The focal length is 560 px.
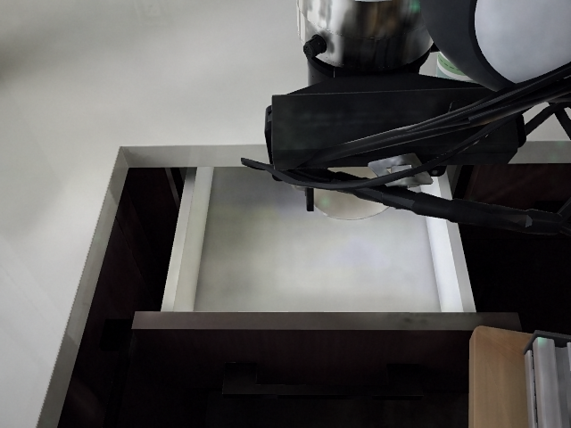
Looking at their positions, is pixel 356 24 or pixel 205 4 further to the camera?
pixel 205 4

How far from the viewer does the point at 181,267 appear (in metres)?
0.62

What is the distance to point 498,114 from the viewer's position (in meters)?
0.21

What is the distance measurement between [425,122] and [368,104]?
73mm

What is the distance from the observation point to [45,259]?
54.4 cm

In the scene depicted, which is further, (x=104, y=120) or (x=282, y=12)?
(x=282, y=12)

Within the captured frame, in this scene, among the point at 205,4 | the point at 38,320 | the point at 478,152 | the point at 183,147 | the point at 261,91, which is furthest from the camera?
the point at 205,4

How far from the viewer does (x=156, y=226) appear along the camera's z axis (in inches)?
30.37

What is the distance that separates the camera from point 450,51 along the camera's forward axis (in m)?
0.22

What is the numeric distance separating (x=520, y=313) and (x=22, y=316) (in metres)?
0.77

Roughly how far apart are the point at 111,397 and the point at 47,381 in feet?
0.40

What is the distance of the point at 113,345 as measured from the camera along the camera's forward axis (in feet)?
2.01

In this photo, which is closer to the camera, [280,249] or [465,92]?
[465,92]

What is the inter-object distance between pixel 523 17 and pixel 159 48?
64.5 cm

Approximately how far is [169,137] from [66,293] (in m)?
0.22

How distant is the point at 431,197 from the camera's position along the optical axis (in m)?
0.28

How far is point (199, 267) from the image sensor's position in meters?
0.71

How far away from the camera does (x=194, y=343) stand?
1.849 feet

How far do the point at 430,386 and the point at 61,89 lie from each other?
1.902 ft

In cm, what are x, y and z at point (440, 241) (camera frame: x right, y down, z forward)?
(18.5, 3.2, 66.4)

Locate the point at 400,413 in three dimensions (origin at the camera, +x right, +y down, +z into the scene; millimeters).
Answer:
(266, 463, 1290)

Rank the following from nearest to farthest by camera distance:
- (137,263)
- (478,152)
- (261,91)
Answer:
(478,152) → (261,91) → (137,263)

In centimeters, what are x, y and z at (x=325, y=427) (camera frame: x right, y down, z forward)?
(9.1, 49.1, 127.7)
